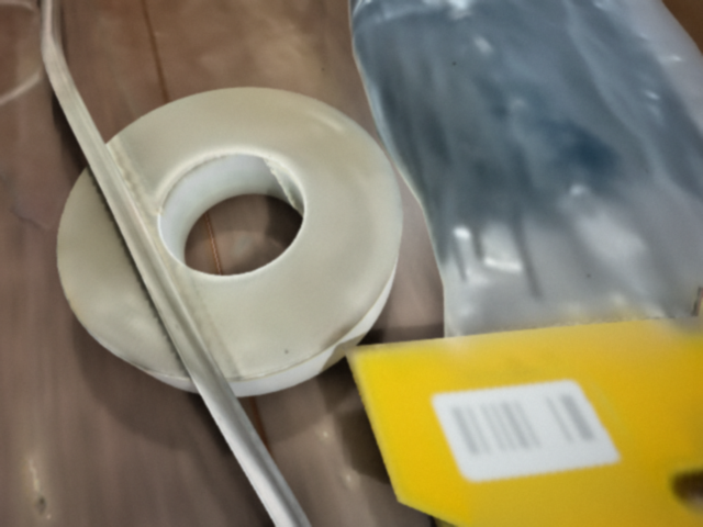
(1) Find the depth of the white power cord at (265, 466).
Solution: 3.7 in
(2) distance the point at (576, 389) and the white power cord at (265, 466)
Solution: 2.8 in
(3) Measure how far the point at (254, 372) and the point at (465, 81) are from each other.
Solution: 4.0 in
(4) I'd like to know the distance between the point at (581, 112) and the point at (482, 161).
Solution: 1.3 in
(5) What's the depth of the point at (364, 309) in this frame?
Solution: 4.4 in
(6) How much distance lies between the point at (364, 309) and the point at (453, 287), point to point?
Solution: 1.1 in
